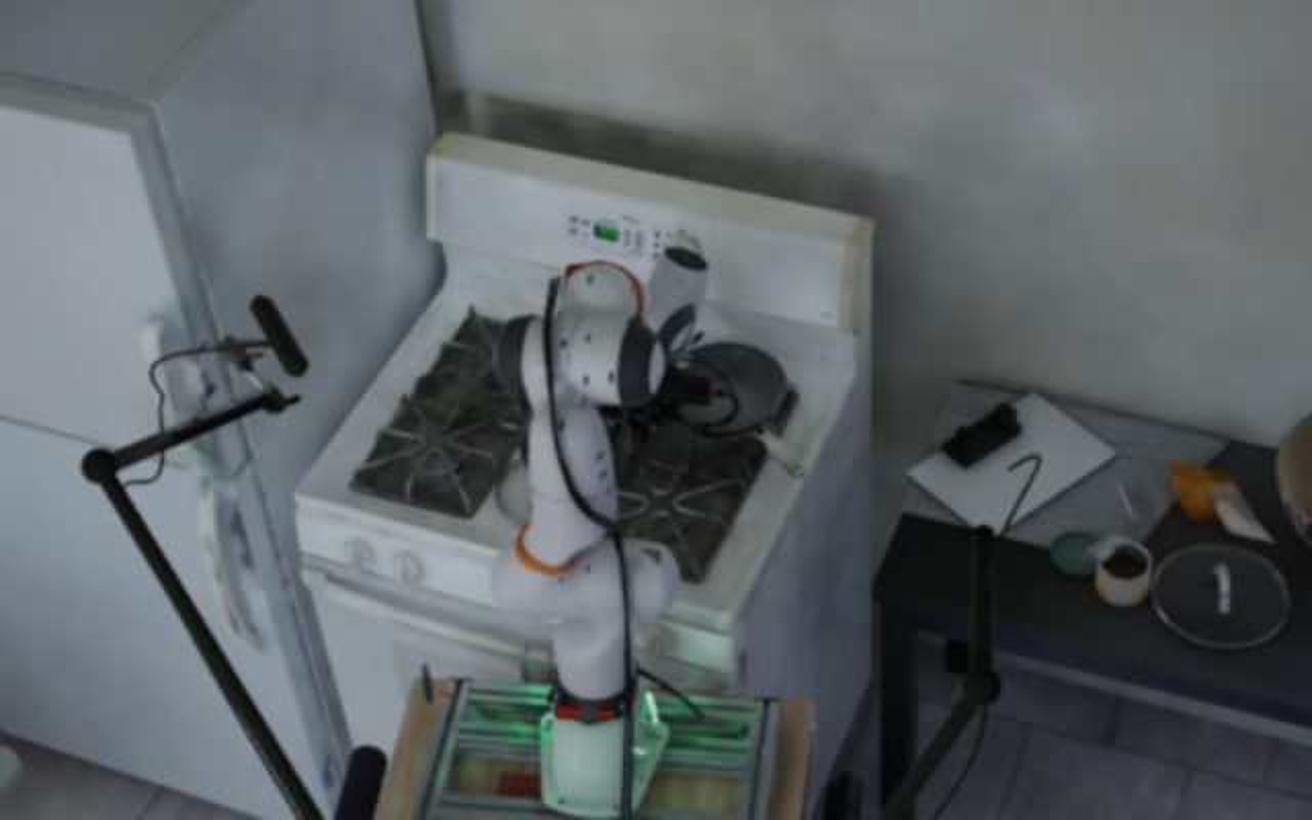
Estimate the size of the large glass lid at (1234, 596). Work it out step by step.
Actual size ≈ 21.2 cm
Edge pixels: (1152, 596), (1289, 596)
Size in pixels = 1289 − 1152 = 137 px
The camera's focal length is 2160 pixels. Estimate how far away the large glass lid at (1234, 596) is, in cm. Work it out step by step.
Distance = focal length × actual size ÷ size in pixels = 2160 × 21.2 ÷ 137 = 334.2 cm
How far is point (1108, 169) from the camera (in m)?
3.364
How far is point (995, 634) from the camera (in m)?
3.444
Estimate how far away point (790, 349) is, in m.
3.596
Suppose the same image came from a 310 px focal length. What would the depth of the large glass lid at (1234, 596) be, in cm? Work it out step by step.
Distance = focal length × actual size ÷ size in pixels = 310 × 21.2 ÷ 137 = 48.0 cm
